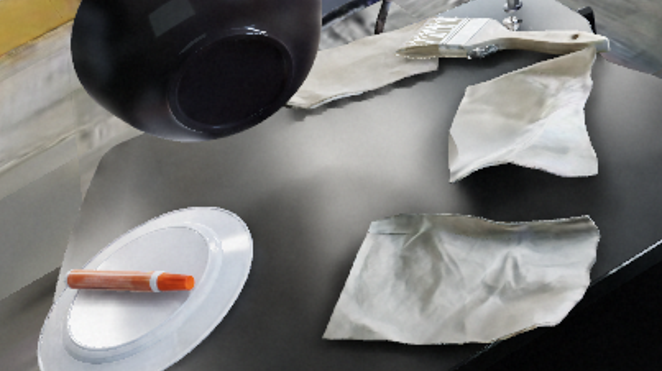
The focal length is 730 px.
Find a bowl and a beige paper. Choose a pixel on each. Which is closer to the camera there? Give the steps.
Bowl: at (196, 41), depth ≈ 49.9 cm
Beige paper: at (544, 114), depth ≈ 56.1 cm
Depths: 49.9 < 56.1
Answer: bowl
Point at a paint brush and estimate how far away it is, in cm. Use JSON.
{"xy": [462, 32], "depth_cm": 68.2}
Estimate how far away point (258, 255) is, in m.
0.571
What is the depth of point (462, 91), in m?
0.637
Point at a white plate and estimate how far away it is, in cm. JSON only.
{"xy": [120, 330], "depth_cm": 54.4}
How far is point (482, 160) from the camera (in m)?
0.518
